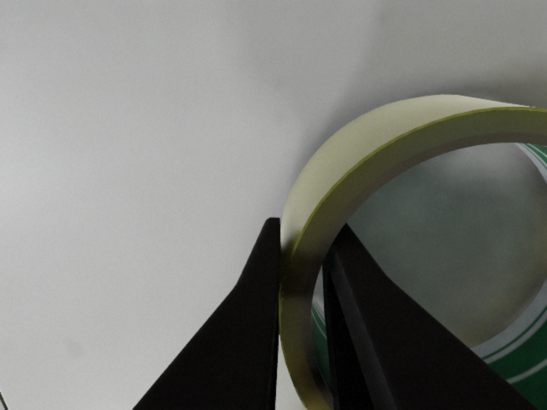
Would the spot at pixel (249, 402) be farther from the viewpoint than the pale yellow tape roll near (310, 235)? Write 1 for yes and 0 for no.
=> 0
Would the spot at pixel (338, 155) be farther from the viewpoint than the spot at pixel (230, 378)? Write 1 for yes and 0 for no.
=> 1
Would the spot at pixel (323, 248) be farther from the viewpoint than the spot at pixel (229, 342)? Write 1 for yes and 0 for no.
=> 1
